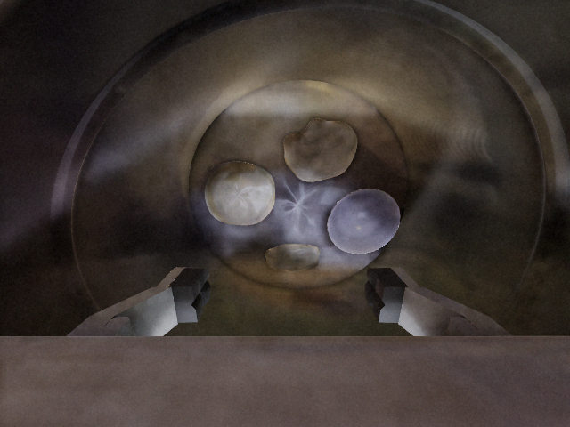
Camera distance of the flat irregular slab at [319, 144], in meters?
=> Its depth is about 0.392 m.
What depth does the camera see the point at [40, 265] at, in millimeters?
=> The depth is 173 mm.
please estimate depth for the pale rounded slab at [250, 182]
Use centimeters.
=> It's 42.2 cm away.
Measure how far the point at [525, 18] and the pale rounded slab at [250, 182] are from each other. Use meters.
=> About 0.370 m apart.
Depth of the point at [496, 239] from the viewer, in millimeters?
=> 260 mm, roughly.
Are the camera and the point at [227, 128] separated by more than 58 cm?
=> No.
